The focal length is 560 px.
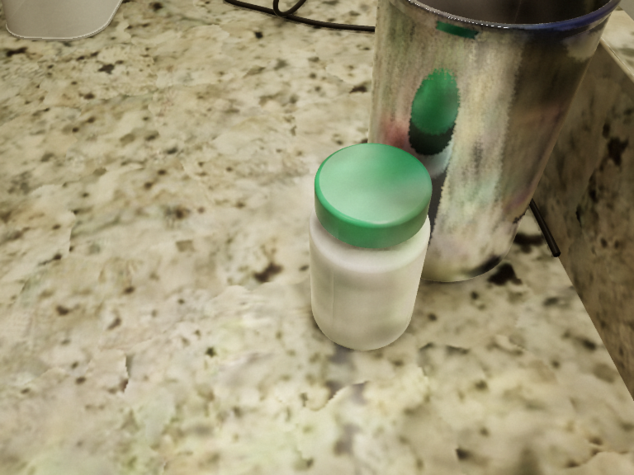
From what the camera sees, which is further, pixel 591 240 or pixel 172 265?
pixel 172 265

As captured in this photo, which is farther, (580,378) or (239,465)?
(580,378)

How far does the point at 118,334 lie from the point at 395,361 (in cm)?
12.9

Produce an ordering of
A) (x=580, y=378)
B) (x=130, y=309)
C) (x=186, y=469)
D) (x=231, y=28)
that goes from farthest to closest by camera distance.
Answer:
(x=231, y=28) → (x=130, y=309) → (x=580, y=378) → (x=186, y=469)

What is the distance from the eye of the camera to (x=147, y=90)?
1.249ft

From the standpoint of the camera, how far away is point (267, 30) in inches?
16.82

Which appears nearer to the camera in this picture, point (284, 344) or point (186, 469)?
point (186, 469)

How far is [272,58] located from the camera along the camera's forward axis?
403 mm

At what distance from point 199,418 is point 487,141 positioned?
16.1 cm

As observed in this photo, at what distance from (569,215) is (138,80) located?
0.291m

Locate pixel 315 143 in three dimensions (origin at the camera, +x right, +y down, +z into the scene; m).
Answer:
(-0.001, -0.058, 0.344)

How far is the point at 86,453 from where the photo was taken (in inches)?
8.90

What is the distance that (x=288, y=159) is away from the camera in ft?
1.100

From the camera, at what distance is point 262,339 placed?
0.258 metres

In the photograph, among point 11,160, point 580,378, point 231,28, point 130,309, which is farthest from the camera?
point 231,28

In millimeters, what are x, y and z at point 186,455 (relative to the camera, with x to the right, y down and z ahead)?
(-53, 88, 225)

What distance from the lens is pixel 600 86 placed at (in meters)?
0.234

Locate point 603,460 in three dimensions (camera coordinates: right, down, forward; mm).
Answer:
(115, 89, 222)

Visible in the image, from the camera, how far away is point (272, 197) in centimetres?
31.5

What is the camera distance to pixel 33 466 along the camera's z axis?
22.3cm

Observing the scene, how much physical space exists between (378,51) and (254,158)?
0.462ft

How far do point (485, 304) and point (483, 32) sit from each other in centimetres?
14.1

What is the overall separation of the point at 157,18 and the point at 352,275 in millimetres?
330
